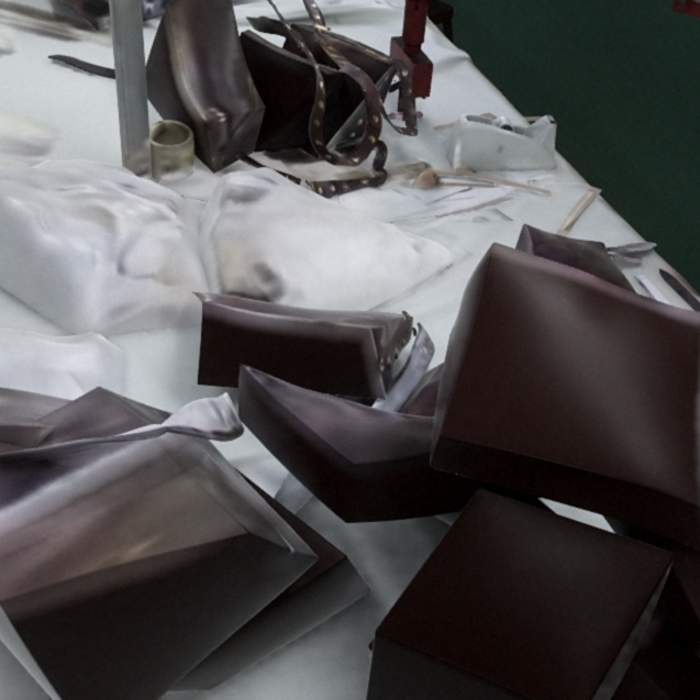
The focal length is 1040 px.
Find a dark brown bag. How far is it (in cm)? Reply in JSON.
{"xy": [287, 333], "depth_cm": 143.0}
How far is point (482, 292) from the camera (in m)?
1.124
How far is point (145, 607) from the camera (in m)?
0.960
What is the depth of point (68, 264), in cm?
156.1
